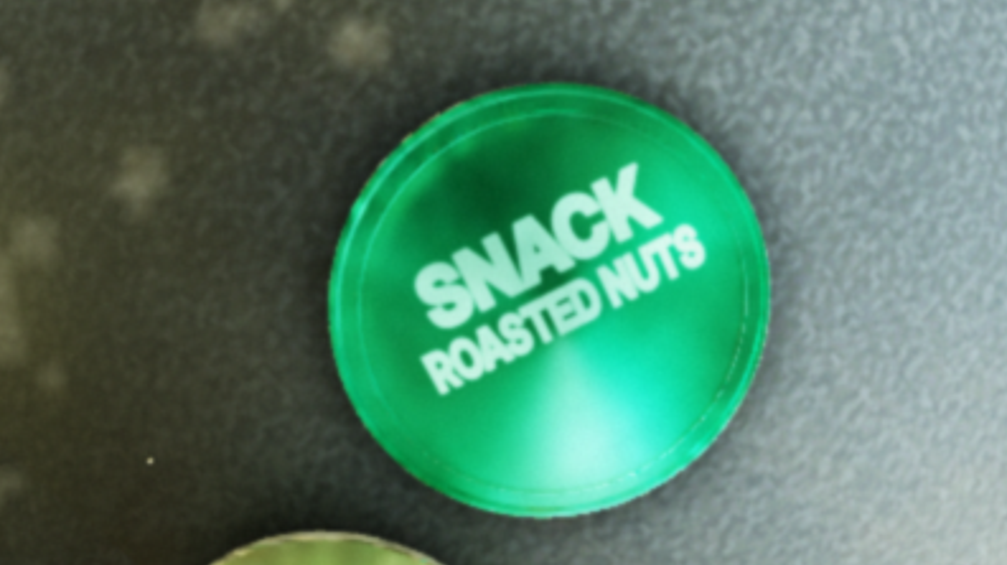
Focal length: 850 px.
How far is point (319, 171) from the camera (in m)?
0.156
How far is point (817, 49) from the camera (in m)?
0.153
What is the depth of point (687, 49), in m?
0.153
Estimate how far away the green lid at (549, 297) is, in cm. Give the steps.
True span ≈ 8.6 cm
Edges: (391, 456), (705, 142)
Span in pixels = sqrt((705 - 391)^2 + (456 - 142)^2) = 444 px
Distance = focal length * true span / span in pixels = 850 * 8.6 / 444 = 16.5 cm
